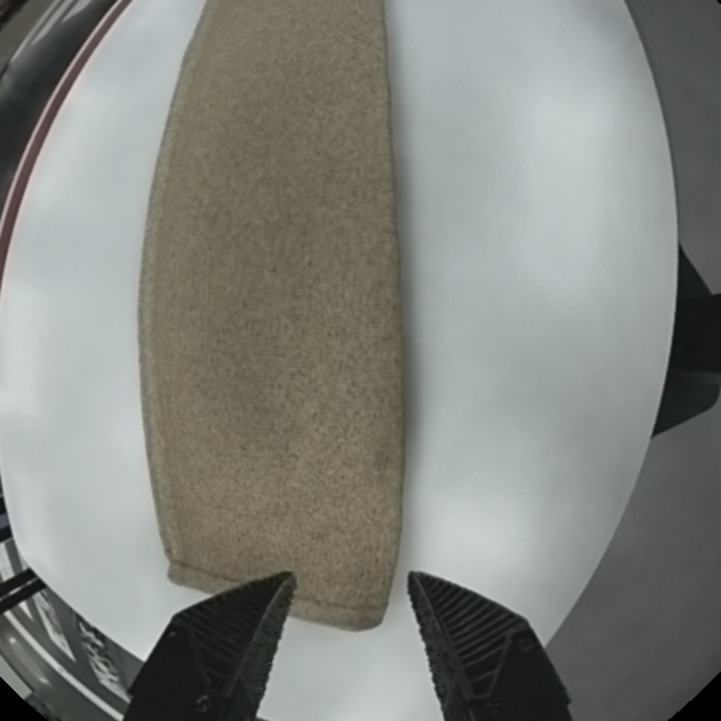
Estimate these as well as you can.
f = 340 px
[request] Using depth, how far is pixel [570, 70] from the long brown towel located at [299, 206]?
[reply] About 22.0 centimeters.
[request] What is the depth value of pixel [162, 434]?
[reply] About 18.1 centimeters.
[request] Tell me the distance from the camera to pixel [617, 243].
[reply] About 15.0 centimeters.
[request] Depth estimate for the long brown towel located at [299, 206], please.
[reply] About 16.4 centimeters.
[request] How far does the camera sit from pixel [232, 566]?
[reply] About 17.6 centimeters.
[request] Taking depth into account, what's the distance between pixel [617, 243] and pixel [600, 403]?
[reply] About 9.3 centimeters.
[request] what is distance between pixel [232, 566] and pixel [220, 186]
[reply] About 23.2 centimeters.
